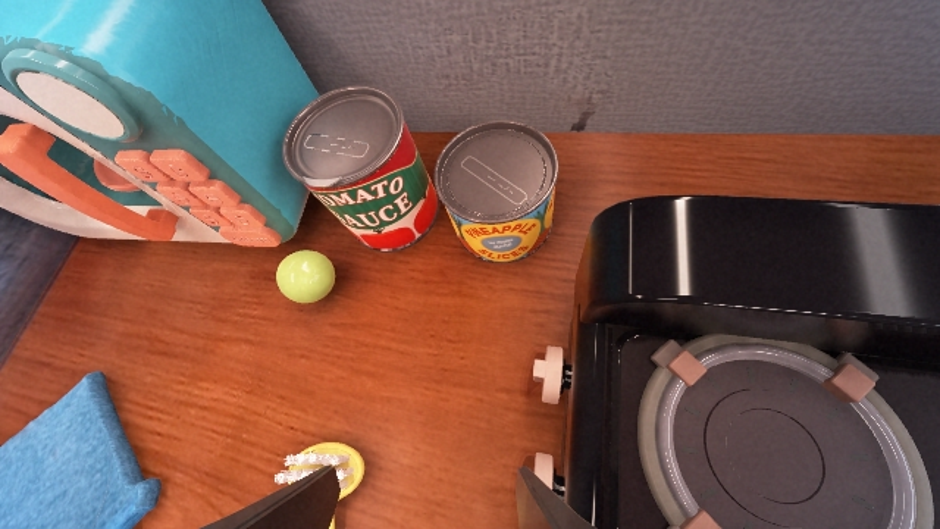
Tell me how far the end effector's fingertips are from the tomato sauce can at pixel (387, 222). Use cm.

14.8 cm

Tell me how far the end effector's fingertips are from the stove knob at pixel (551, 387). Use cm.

7.8 cm

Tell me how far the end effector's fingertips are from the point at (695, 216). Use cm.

12.4 cm

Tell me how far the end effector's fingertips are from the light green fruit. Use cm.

15.3 cm

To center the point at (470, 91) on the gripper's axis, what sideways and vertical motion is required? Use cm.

right by 1.3 cm, up by 9.8 cm

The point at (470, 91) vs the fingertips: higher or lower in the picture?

higher

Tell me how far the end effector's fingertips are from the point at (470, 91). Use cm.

22.8 cm

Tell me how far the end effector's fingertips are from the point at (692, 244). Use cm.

11.5 cm

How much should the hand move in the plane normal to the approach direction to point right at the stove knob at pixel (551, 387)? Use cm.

right by 4.9 cm, down by 2.1 cm

